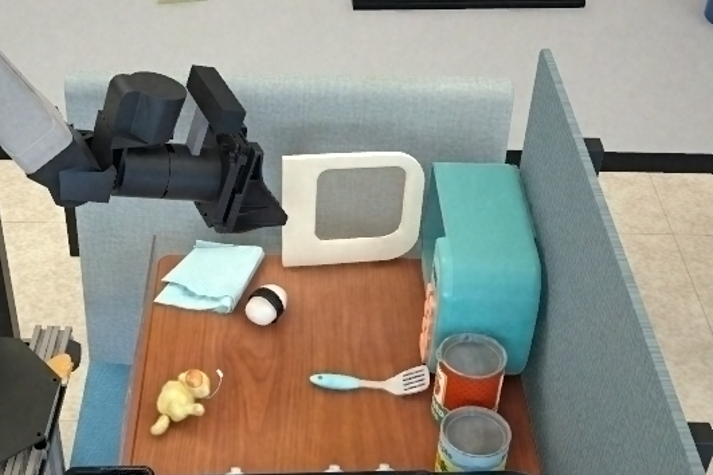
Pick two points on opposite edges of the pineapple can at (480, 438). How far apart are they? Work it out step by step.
Actual span ≈ 6.7 cm
Opposite edges: (439, 438), (511, 438)
Span in the image = 511 − 439 = 72 px
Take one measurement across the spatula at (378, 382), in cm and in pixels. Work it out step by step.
Actual span ≈ 10.5 cm
Opposite edges: (328, 387), (429, 378)
Span in the image = √((429 − 328)² + (387 − 378)²) = 101 px
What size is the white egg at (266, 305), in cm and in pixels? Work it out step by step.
Actual span ≈ 4.2 cm
Opposite edges: (266, 286), (266, 324)
Span in the image = 324 − 286 = 38 px
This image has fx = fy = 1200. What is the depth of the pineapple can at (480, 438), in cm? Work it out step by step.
Depth = focal length × actual span / span in the image = 1200 × 6.7 / 72 = 111.7 cm
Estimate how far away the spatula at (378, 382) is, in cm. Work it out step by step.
Depth = focal length × actual span / span in the image = 1200 × 10.5 / 101 = 124.8 cm
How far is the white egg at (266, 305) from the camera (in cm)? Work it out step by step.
Depth = focal length × actual span / span in the image = 1200 × 4.2 / 38 = 132.6 cm
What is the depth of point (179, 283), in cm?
135.5
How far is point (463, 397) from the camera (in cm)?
116.2
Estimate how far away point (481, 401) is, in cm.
116.5
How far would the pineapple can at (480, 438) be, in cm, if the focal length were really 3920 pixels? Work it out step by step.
Depth = focal length × actual span / span in the image = 3920 × 6.7 / 72 = 364.8 cm
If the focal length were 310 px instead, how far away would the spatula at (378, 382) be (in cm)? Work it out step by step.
Depth = focal length × actual span / span in the image = 310 × 10.5 / 101 = 32.2 cm
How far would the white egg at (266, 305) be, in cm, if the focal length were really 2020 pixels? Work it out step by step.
Depth = focal length × actual span / span in the image = 2020 × 4.2 / 38 = 223.3 cm
